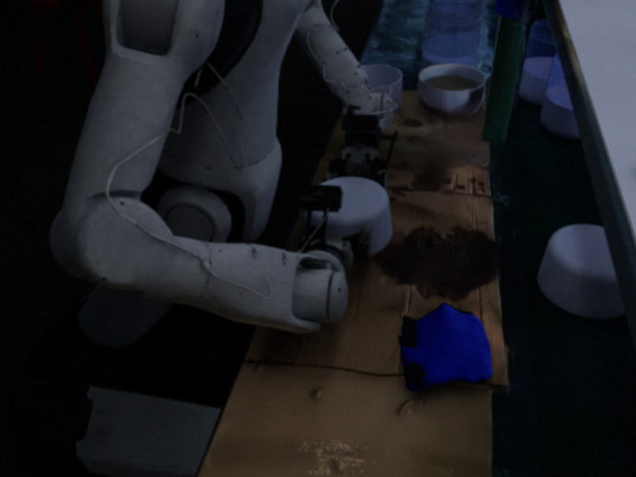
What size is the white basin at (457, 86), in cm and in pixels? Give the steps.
True span: about 16.4 cm
Edges: (417, 91), (484, 91)
Apparent span = 484 - 417 = 67 px
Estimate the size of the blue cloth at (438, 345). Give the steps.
True span: about 13.9 cm
Edges: (400, 352), (486, 338)
Apparent span = sqrt((486 - 400)^2 + (352 - 338)^2) = 87 px
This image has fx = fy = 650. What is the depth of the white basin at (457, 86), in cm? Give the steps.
Depth = focal length * true span / apparent span = 650 * 16.4 / 67 = 159.1 cm
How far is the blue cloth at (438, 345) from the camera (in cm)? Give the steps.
Depth = focal length * true span / apparent span = 650 * 13.9 / 87 = 103.9 cm
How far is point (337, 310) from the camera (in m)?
0.911
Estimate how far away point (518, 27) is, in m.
1.370
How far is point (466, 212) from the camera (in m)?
1.293
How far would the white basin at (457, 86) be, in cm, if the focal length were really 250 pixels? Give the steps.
Depth = focal length * true span / apparent span = 250 * 16.4 / 67 = 61.2 cm
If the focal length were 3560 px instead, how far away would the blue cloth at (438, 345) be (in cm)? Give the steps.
Depth = focal length * true span / apparent span = 3560 * 13.9 / 87 = 568.8 cm
